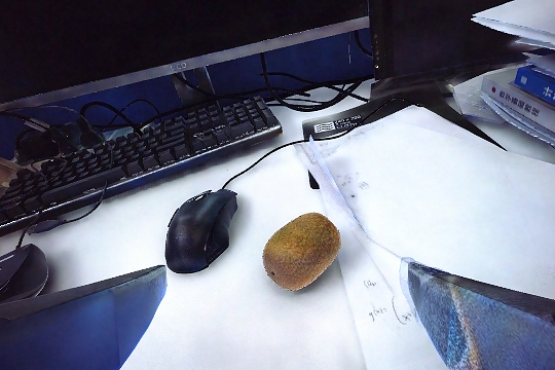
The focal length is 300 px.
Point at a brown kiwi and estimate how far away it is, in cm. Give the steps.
Pixel: (282, 260)
Endpoints: (271, 279), (330, 221)
Size in pixels = √((330 − 271)² + (279 − 221)²) = 83 px
Real size ≈ 6.8 cm
Distance from the camera = focal length × real size ÷ size in pixels = 300 × 6.8 ÷ 83 = 24.6 cm
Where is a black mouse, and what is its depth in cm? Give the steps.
Pixel: (211, 219)
Endpoints: (168, 223), (229, 237)
Size in pixels = √((229 − 168)² + (237 − 223)²) = 63 px
Real size ≈ 6.4 cm
Distance from the camera = focal length × real size ÷ size in pixels = 300 × 6.4 ÷ 63 = 30.5 cm
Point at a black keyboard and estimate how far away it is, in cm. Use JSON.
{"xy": [248, 123], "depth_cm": 46.3}
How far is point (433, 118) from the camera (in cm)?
45.0
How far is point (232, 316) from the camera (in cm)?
25.0
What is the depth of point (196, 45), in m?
0.452
